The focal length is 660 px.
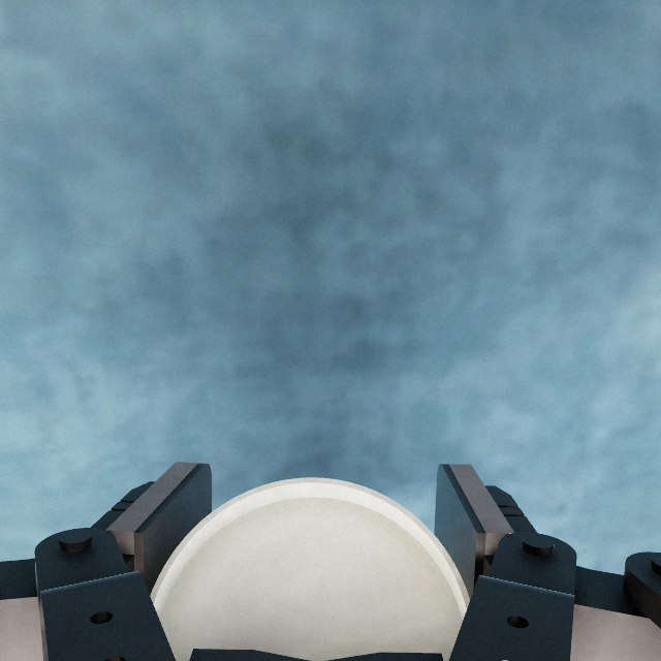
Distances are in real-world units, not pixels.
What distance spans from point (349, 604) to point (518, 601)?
0.039 m

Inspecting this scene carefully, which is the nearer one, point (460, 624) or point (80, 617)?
point (80, 617)

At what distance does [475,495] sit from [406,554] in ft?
0.066

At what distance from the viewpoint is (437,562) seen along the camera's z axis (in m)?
0.117

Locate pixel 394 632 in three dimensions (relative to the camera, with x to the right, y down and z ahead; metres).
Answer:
(0.011, 0.050, 0.111)

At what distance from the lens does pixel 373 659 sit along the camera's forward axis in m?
0.081

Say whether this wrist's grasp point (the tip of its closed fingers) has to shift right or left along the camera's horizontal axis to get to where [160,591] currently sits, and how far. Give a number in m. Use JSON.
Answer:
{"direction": "left", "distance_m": 0.026}

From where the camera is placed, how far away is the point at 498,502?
5.37 inches

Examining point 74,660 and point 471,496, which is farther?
point 471,496

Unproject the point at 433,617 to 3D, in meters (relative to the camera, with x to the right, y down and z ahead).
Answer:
(0.017, 0.048, 0.112)

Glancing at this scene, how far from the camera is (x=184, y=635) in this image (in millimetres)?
111

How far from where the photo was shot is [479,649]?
73mm

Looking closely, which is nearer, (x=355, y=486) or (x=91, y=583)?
(x=91, y=583)

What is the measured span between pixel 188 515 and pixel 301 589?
0.031m

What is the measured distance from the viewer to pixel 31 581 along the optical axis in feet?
0.337

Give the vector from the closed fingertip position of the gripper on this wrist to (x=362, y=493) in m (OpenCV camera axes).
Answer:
(0.008, -0.010, -0.028)

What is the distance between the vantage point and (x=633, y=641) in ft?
0.321

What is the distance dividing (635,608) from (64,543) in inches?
3.42

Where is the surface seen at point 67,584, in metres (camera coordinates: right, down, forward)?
(-0.037, 0.036, 0.093)

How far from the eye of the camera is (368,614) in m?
0.113

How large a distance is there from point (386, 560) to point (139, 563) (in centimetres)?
4.3

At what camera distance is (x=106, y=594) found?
0.268 ft

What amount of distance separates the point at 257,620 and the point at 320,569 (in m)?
0.013

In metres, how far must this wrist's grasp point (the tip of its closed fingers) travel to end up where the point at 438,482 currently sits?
0.027
